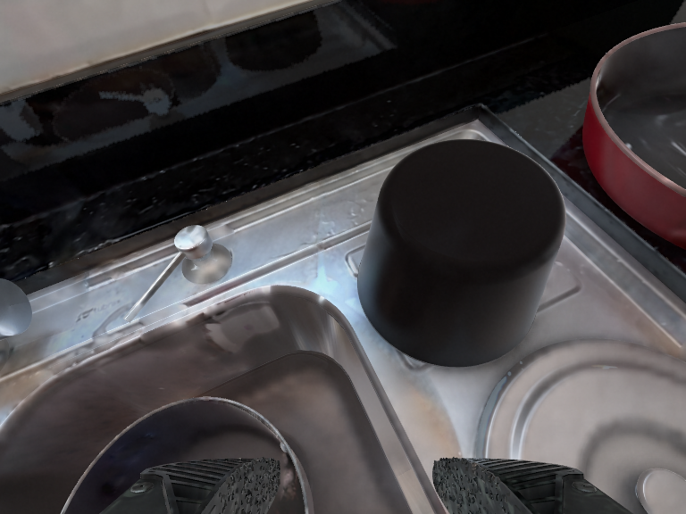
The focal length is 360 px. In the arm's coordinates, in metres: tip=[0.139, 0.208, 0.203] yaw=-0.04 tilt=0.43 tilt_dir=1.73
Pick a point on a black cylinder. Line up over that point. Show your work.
Black cylinder: at (460, 306)
Spot straight below the gripper: (370, 472)
Offset right in the picture ≈ 0.059 m
Offset up in the picture ≈ 0.074 m
Picture right, in the arm's axes = (cos(yaw), sin(yaw)) = (cos(-0.04), sin(-0.04)) = (0.999, -0.040)
Picture up, in the arm's axes = (-sin(yaw), cos(yaw)) = (0.040, 0.999)
Move = offset right × picture right + offset up × picture up = 0.059 × (0.999, -0.040) + 0.074 × (0.040, 0.999) = (0.062, 0.072) m
Target = tip + move = (0.139, 0.208) + (0.062, 0.072) = (0.201, 0.280) m
Distance to move = √(0.062² + 0.072²) = 0.095 m
Lined up already (within 0.02 m)? 0.095 ≥ 0.02, so no
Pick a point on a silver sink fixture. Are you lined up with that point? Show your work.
Silver sink fixture: at (198, 240)
Spot straight below the gripper: (370, 472)
Offset right in the picture ≈ -0.127 m
Offset up in the picture ≈ 0.155 m
Picture right, in the arm's axes = (cos(yaw), sin(yaw)) = (cos(-0.04), sin(-0.04)) = (0.999, -0.040)
Picture up, in the arm's axes = (-sin(yaw), cos(yaw)) = (0.040, 0.999)
Move = offset right × picture right + offset up × picture up = -0.127 × (0.999, -0.040) + 0.155 × (0.040, 0.999) = (-0.121, 0.160) m
Target = tip + move = (0.139, 0.208) + (-0.121, 0.160) = (0.018, 0.368) m
Distance to move = √((-0.121)² + 0.160²) = 0.201 m
Lined up (within 0.02 m)? 0.201 ≥ 0.02, so no
